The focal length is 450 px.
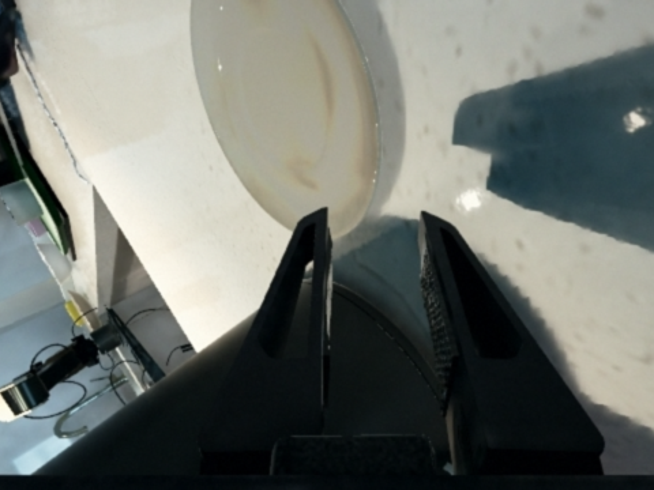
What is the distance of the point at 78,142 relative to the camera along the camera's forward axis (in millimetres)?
525

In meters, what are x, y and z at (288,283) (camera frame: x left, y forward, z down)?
(0.008, 0.099, 0.009)

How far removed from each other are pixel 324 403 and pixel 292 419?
0.02 meters

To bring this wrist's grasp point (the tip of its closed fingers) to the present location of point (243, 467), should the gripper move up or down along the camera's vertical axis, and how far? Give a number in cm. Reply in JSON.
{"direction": "down", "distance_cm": 3.6}

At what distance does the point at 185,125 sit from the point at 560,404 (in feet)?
0.85

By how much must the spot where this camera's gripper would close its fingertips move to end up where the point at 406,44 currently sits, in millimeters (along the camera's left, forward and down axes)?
(-12, 9, -53)

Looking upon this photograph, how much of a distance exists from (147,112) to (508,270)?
0.27 meters

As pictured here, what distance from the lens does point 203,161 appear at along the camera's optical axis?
0.28 m

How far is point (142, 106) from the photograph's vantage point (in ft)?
1.04

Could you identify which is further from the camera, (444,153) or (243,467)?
(444,153)

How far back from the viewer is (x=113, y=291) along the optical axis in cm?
139.2

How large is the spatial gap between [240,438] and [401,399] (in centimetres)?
13.0

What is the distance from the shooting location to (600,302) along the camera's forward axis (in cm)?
12.0

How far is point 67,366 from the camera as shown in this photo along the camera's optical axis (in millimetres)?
1276

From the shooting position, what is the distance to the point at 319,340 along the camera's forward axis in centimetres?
7.8

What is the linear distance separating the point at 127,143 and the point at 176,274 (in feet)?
0.46

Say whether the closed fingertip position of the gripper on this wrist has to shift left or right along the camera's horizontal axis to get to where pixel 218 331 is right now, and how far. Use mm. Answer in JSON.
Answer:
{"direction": "left", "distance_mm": 116}

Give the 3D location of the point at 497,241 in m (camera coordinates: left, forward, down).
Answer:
(-0.053, 0.137, -0.001)

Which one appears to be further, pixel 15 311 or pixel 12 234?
pixel 15 311

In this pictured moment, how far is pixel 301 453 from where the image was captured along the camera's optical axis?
5.4 cm

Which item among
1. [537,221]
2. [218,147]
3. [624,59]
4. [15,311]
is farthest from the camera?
[15,311]

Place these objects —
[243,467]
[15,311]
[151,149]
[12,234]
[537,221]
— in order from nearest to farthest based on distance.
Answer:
[243,467] < [537,221] < [151,149] < [12,234] < [15,311]

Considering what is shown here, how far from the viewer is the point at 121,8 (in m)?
0.27

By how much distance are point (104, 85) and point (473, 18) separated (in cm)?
33.2

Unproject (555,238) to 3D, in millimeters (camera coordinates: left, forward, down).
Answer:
(-63, 122, -2)

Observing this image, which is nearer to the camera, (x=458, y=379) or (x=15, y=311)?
(x=458, y=379)

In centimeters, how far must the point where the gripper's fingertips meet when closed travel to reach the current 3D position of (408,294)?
7.1
